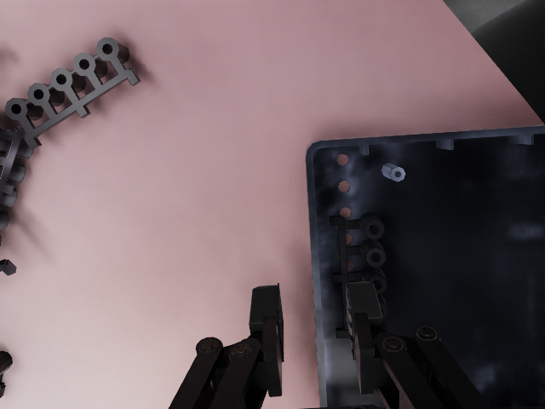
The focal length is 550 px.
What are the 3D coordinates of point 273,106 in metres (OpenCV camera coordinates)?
(0.000, -0.037, 0.207)

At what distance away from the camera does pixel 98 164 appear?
214 millimetres

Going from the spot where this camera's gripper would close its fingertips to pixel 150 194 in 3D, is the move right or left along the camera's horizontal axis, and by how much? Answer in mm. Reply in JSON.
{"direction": "left", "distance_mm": 61}

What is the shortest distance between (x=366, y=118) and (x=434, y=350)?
0.09 metres

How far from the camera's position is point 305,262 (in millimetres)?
215

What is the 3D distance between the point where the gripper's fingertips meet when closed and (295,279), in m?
0.03

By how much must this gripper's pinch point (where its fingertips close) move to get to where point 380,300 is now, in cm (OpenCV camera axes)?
(2.6, 0.5, 1.7)

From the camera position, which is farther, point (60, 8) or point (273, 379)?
point (60, 8)

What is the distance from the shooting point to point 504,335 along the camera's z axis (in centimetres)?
21.2

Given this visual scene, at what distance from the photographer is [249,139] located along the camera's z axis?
21.0cm

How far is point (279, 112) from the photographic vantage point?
20.8 cm

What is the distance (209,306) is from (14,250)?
8.1 centimetres

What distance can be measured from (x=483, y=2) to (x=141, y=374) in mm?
610

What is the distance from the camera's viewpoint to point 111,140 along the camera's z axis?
0.696 ft

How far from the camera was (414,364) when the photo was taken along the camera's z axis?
5.66 inches

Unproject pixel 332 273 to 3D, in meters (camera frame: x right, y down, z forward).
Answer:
(0.023, 0.026, 0.211)

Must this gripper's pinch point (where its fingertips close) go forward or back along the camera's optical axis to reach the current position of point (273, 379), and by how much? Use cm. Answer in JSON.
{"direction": "back", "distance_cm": 2.6}

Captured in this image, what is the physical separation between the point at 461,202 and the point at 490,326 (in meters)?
0.05

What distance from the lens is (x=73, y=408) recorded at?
228 mm

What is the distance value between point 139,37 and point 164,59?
12 mm

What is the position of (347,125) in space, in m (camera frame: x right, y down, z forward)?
(0.028, -0.029, 0.207)

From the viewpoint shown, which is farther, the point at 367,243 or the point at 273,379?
the point at 367,243

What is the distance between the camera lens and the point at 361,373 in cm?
15.5

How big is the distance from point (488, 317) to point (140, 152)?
0.15 m
